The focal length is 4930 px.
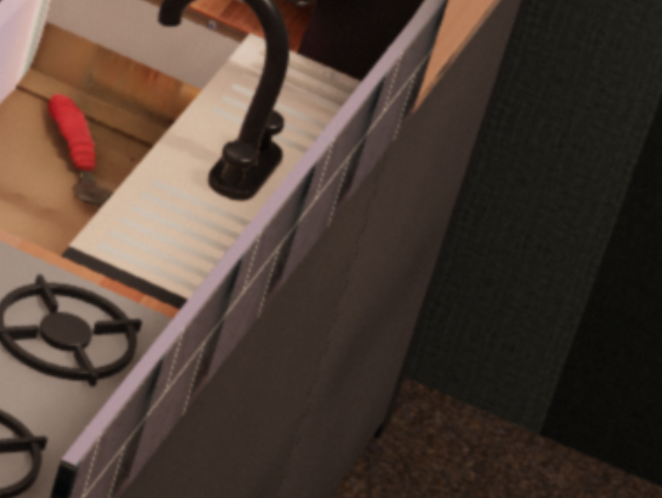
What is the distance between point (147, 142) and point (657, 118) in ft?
1.847

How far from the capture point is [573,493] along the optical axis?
4031mm

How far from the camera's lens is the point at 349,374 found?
12.295ft

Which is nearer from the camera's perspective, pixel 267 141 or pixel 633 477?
pixel 267 141

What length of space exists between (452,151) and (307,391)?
0.882ft

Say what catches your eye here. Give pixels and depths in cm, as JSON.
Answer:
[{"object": "spoon", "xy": [86, 184], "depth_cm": 345.7}]

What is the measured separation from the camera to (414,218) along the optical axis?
372.8cm

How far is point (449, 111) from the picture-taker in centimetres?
367.4

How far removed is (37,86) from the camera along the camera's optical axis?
3535mm

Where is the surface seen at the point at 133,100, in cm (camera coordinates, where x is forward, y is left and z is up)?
(353.3, 14.1, 10.6)

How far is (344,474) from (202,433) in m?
0.664

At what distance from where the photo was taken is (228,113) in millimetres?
3389

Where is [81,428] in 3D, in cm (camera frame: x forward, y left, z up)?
(306.1, 15.5, -11.1)

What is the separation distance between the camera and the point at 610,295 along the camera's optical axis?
157.63 inches

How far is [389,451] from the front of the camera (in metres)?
4.015

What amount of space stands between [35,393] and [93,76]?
50.7 cm
